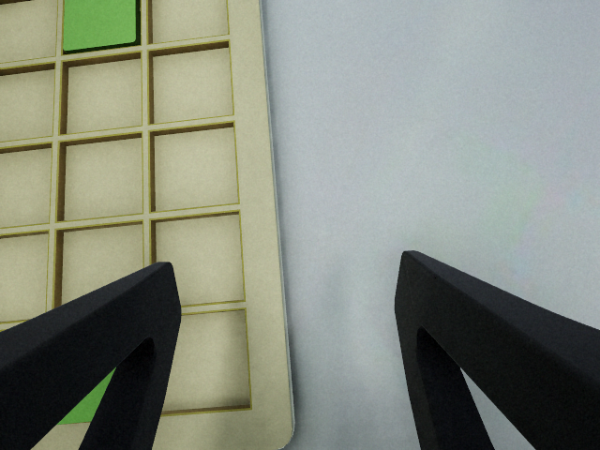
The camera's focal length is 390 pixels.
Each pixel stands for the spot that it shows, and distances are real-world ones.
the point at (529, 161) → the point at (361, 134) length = 5.2 centimeters
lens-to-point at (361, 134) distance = 12.5 centimeters
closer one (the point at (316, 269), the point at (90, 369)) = the point at (90, 369)
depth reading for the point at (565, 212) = 11.6 centimeters
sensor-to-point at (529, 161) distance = 11.9 centimeters
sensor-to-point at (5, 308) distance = 11.7 centimeters
